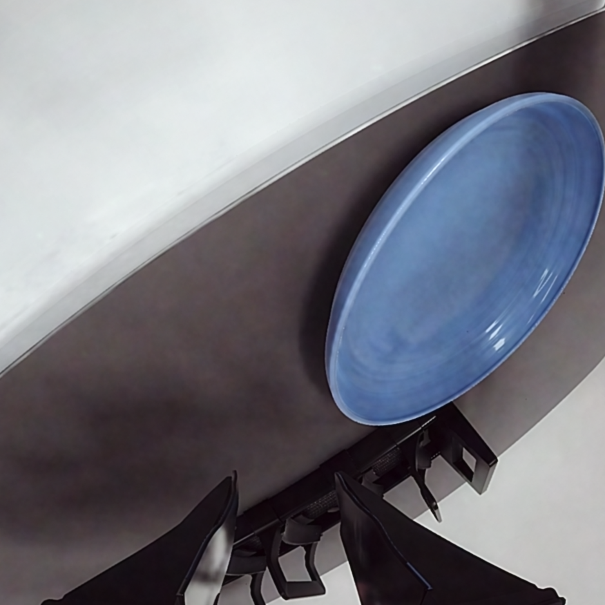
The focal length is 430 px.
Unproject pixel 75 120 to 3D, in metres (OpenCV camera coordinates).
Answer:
(-0.057, -0.047, 0.091)

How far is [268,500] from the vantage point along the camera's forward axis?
298 mm

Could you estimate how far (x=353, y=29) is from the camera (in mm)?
112

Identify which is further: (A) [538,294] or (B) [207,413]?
(A) [538,294]

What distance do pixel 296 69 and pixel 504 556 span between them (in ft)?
2.676

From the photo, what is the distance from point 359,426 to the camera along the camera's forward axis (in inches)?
11.57

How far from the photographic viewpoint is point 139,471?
0.671ft

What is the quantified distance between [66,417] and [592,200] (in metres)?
0.301

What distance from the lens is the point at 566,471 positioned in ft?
2.189

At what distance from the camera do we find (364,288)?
0.614 feet

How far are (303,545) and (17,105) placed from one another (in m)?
0.409

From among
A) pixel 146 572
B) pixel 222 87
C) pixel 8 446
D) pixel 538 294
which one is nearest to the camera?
pixel 146 572

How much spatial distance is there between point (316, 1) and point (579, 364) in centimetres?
71.4

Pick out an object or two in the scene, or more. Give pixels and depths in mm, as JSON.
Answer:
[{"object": "blue plate", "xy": [536, 197], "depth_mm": 214}, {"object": "black dish rack", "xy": [279, 533], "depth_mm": 294}]

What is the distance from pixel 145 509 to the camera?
9.21 inches

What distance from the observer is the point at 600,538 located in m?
0.567

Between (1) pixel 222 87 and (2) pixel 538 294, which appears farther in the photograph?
(2) pixel 538 294

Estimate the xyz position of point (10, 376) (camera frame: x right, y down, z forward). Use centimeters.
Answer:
(-10.7, 2.7, 13.0)
